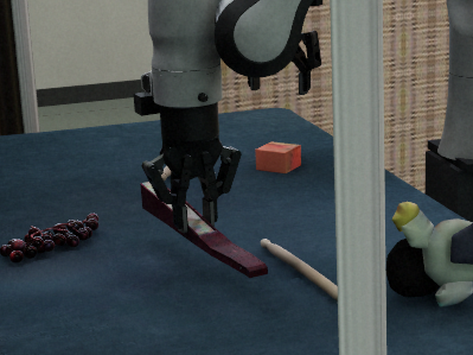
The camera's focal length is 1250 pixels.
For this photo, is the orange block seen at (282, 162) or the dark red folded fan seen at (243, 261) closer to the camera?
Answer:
It looks like the dark red folded fan is nearer.
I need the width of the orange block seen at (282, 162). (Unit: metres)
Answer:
I'd put it at 0.08m.
